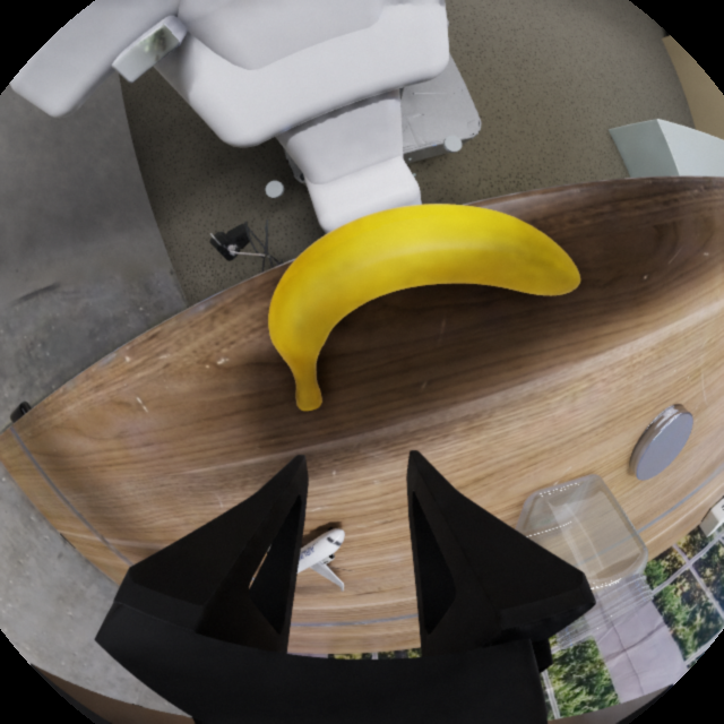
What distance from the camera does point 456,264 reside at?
113mm

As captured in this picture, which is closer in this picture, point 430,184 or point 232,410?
point 232,410

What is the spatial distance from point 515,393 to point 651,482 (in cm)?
27.8

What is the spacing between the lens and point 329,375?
0.17 m

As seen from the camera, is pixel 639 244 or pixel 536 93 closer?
pixel 639 244

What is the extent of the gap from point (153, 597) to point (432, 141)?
843 mm

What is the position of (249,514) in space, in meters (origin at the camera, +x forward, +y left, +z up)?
(0.064, 0.027, -0.036)

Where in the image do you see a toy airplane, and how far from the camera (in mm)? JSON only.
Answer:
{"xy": [324, 550], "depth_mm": 213}

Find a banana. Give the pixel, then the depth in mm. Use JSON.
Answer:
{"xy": [446, 243], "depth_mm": 108}

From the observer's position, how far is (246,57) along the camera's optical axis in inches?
7.04

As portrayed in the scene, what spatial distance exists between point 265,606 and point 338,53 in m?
0.42

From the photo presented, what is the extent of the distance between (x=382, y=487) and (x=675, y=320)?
26.5cm

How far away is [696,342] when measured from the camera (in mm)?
156

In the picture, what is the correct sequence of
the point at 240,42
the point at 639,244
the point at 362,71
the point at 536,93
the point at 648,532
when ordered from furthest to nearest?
the point at 536,93, the point at 648,532, the point at 362,71, the point at 240,42, the point at 639,244

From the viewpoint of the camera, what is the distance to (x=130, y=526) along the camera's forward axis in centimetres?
26.6

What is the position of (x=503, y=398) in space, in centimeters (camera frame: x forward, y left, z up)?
(17.7, -8.8, -2.3)

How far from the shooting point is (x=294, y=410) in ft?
0.60

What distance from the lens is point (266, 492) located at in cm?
7.5

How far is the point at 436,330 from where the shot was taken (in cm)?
15.9
